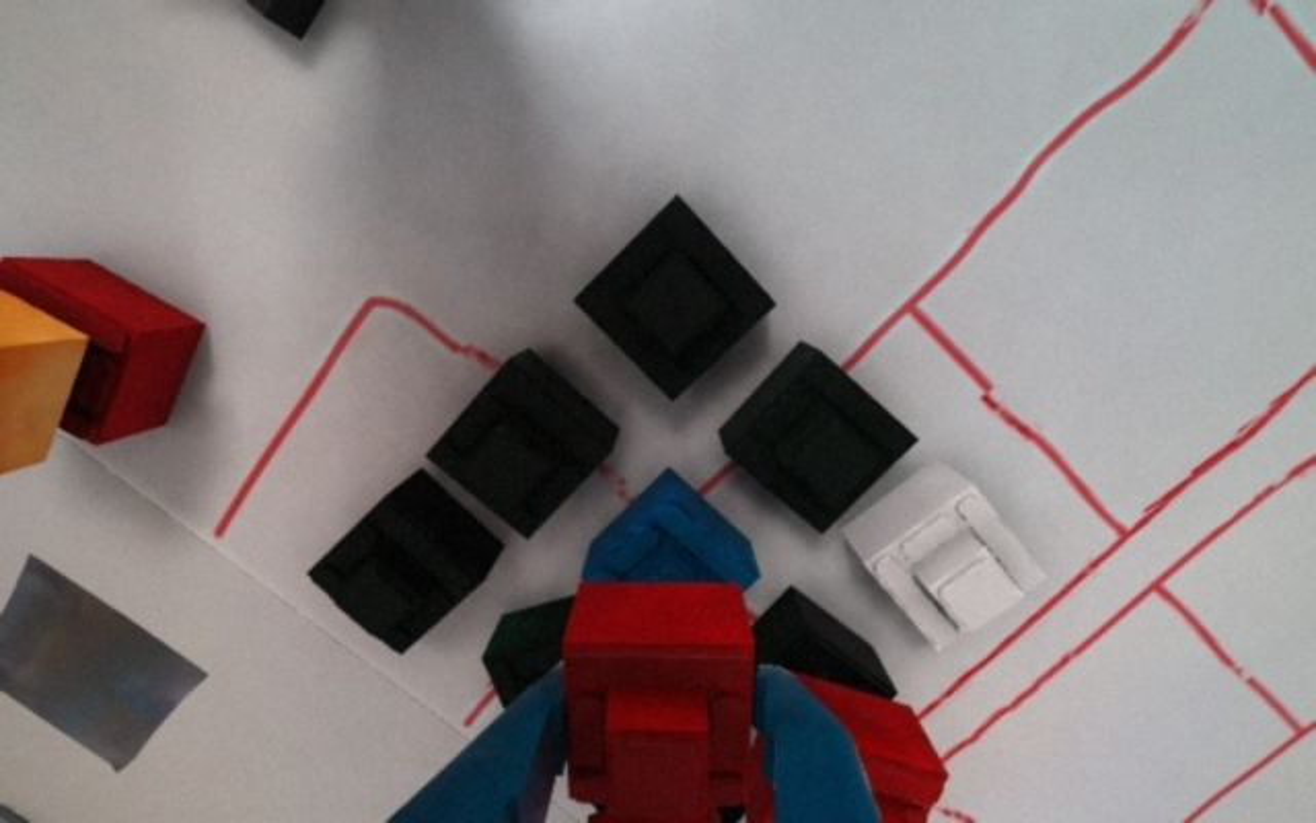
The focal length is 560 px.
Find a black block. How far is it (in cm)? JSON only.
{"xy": [420, 577], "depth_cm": 13.7}
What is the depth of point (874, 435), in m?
0.128
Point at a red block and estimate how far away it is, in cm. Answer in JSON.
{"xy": [663, 667], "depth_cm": 9.2}
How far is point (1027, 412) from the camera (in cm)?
14.9
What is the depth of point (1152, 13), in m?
0.127
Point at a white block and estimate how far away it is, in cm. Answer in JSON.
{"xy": [924, 527], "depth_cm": 13.5}
